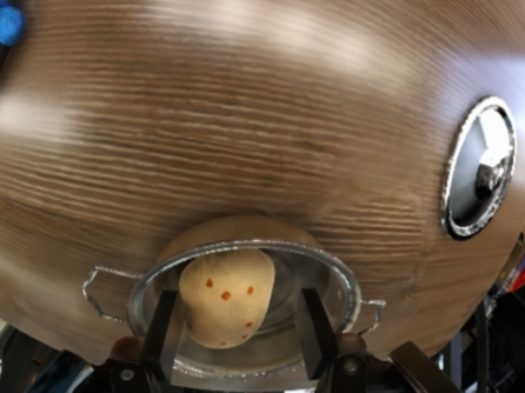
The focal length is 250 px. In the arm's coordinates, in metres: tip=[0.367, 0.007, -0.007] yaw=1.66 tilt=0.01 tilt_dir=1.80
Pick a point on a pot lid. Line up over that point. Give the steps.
Pot lid: pixel (474, 153)
Going straight down, the gripper lands at: (239, 281)
Gap right in the picture ~ 0.137 m
Gap up in the picture ~ 0.066 m
Picture right, in the arm's axes = (cos(yaw), sin(yaw)) = (cos(1.66), sin(1.66)) = (-0.089, 0.996)
Picture up, in the arm's axes = (-sin(yaw), cos(yaw)) = (-0.996, -0.089)
Move = gap right * picture right + gap up * picture up = 0.137 * (-0.089, 0.996) + 0.066 * (-0.996, -0.089) = (-0.078, 0.131) m
Target = tip + move = (0.367, 0.007) + (-0.078, 0.131) = (0.289, 0.138) m
Distance to move = sqrt((-0.078)**2 + 0.131**2) = 0.152 m
Lined up before the move (within 0.02 m)? 0.152 >= 0.02, so no
